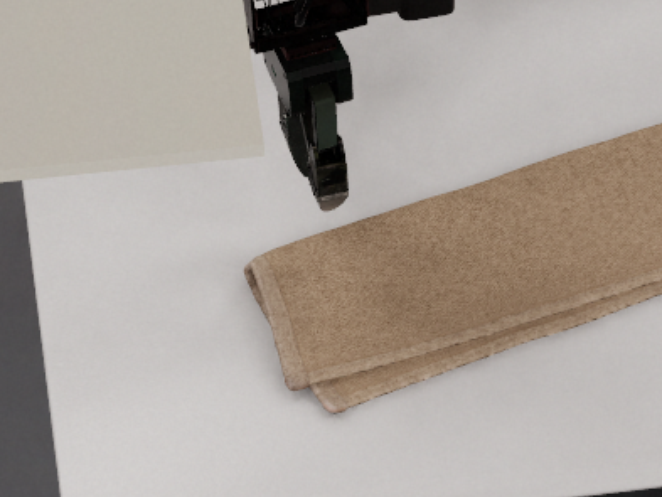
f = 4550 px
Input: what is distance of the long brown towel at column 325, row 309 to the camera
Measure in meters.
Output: 3.82 meters.
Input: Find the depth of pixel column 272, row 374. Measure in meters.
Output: 3.79 meters.
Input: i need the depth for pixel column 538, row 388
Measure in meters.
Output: 3.78 meters.
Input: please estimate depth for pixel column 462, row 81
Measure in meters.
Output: 4.00 meters.
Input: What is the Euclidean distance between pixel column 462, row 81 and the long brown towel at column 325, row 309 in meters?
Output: 0.29 meters.
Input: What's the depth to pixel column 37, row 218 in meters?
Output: 3.91 meters.
